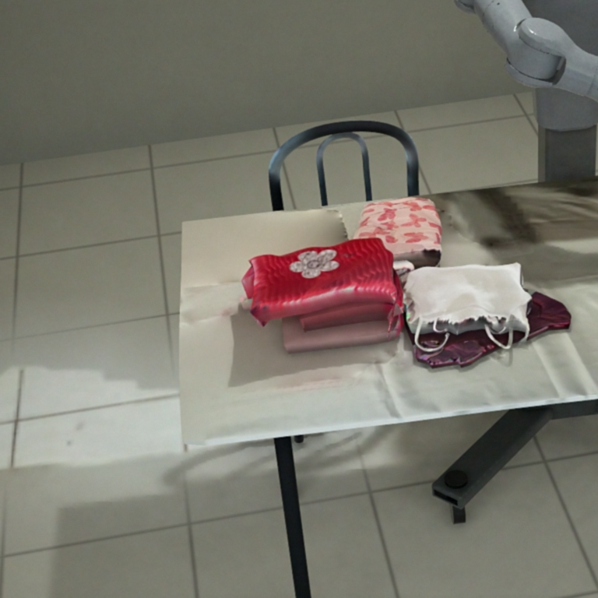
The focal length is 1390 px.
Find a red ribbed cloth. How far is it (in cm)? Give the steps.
Location: (318, 293)
Edges: (320, 329), (326, 246)
Size in the image = √((326 - 320)² + (329 - 246)²) = 83 px
True size ≈ 17.2 cm
Depth = focal length · true size / size in the image = 1390 · 17.2 / 83 = 288.0 cm
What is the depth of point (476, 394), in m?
2.571
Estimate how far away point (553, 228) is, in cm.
301.7
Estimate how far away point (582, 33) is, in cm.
299.0
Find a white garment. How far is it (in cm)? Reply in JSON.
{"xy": [430, 311], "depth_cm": 269.7}
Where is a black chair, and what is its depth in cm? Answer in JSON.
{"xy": [278, 159], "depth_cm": 308.4}
